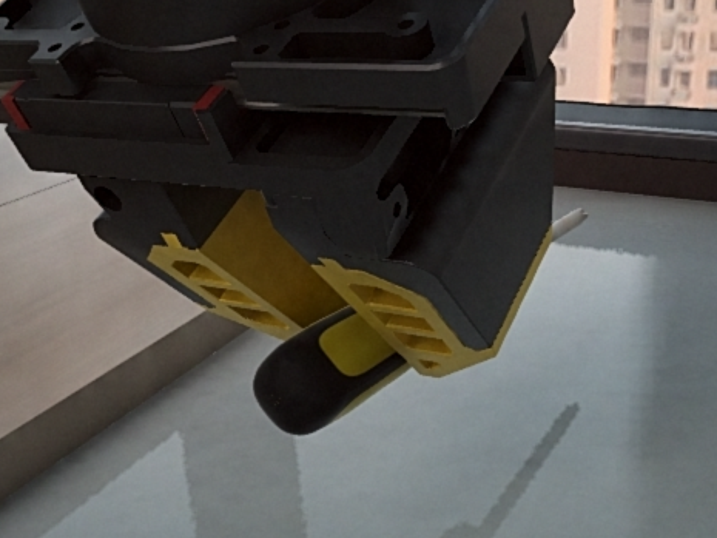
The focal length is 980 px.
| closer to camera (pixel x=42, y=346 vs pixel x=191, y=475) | Pixel x=191, y=475. |
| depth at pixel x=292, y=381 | 0.185 metres. |
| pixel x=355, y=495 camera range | 0.242 metres. |
